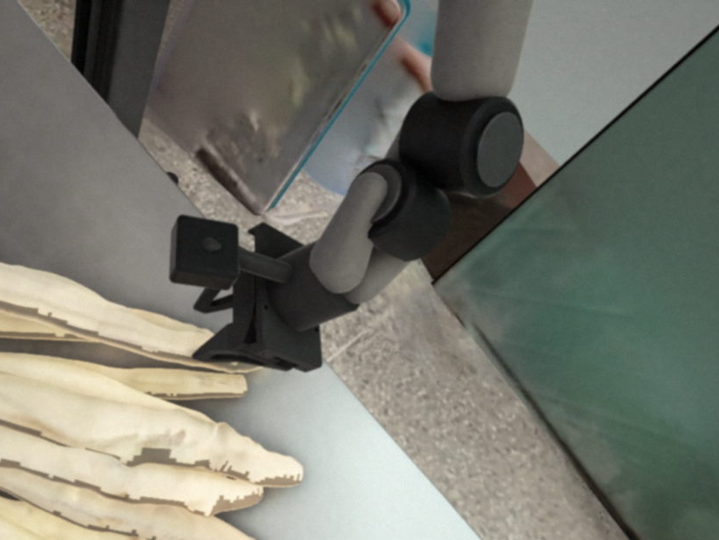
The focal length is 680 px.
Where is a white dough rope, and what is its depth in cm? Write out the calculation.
Location: (41, 400)
Edges: (66, 446), (78, 391)
Apparent size = √((78 − 66)² + (446 − 391)²) = 56 px
Physical size ≈ 4.0 cm
Distance = focal length × physical size / apparent size = 680 × 4.0 / 56 = 48.6 cm
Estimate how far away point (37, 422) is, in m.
0.485
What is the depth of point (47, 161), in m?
0.650
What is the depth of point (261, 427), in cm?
60.0
